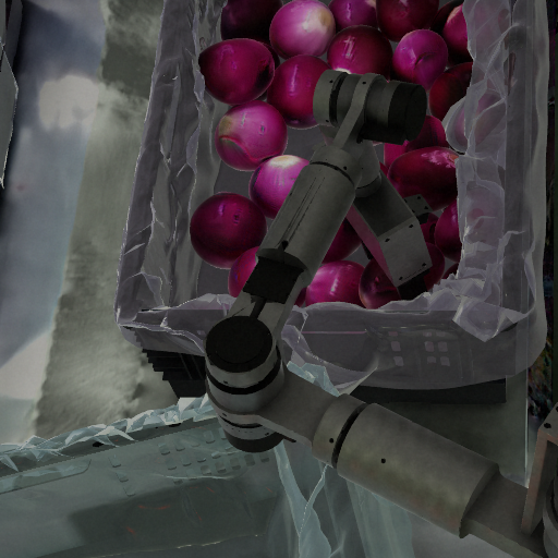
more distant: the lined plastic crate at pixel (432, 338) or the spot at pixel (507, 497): the lined plastic crate at pixel (432, 338)
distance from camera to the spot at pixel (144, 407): 5.9 feet
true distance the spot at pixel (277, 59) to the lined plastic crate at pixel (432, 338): 1.7 feet
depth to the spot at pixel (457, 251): 5.6 feet
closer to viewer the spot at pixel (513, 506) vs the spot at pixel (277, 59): the spot at pixel (513, 506)
